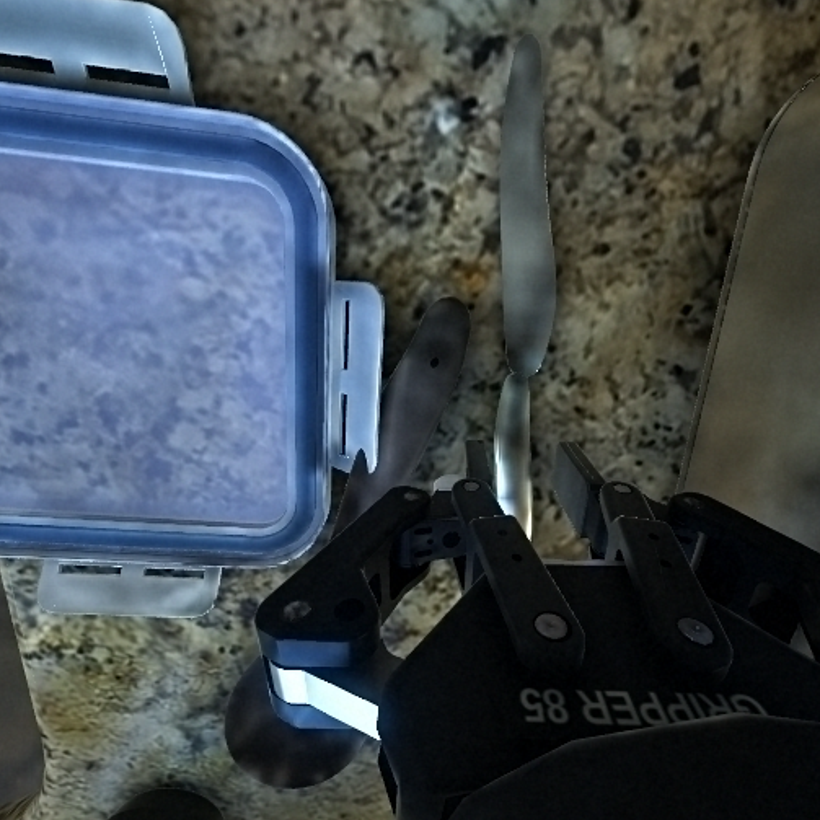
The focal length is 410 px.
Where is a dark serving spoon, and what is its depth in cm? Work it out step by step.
Pixel: (445, 323)
Edges: (380, 412), (431, 438)
Size in pixels = sqrt((431 - 380)^2 + (438 - 412)^2) = 57 px
Real size ≈ 2.3 cm
Distance = focal length * real size / size in pixels = 410 * 2.3 / 57 = 16.5 cm
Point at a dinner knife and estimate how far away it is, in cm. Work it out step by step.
Pixel: (524, 264)
Edges: (502, 288), (555, 289)
Size in pixels = sqrt((555 - 502)^2 + (289 - 288)^2) = 53 px
Real size ≈ 2.1 cm
Distance = focal length * real size / size in pixels = 410 * 2.1 / 53 = 16.2 cm
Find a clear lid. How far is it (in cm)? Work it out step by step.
Pixel: (155, 365)
Edges: (151, 5), (151, 615)
Size in pixels = 615 - 5 = 610 px
Real size ≈ 22.7 cm
Distance = focal length * real size / size in pixels = 410 * 22.7 / 610 = 15.3 cm
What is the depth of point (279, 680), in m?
0.078
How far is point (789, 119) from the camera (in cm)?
13.3
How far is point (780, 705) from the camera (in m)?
0.066
